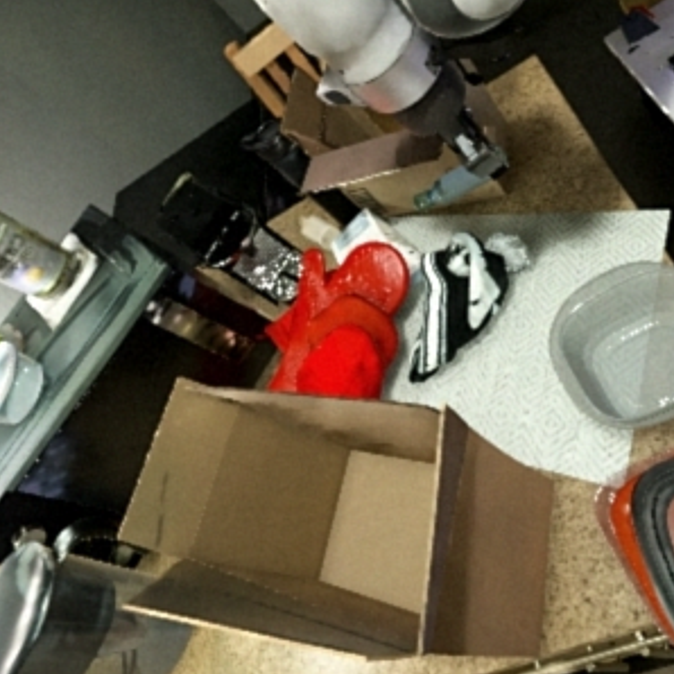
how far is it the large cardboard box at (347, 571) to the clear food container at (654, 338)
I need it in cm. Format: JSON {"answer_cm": 49.3}
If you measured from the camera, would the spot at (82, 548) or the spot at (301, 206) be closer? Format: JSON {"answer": "spot at (82, 548)"}
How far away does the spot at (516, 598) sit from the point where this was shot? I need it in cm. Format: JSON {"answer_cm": 63.8}
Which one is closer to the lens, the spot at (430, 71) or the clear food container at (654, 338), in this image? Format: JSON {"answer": "spot at (430, 71)"}
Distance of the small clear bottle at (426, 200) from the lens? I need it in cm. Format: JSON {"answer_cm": 69.2}
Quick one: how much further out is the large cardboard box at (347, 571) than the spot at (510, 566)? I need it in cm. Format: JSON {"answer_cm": 22.7}
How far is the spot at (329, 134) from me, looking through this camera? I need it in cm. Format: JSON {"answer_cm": 99.1}
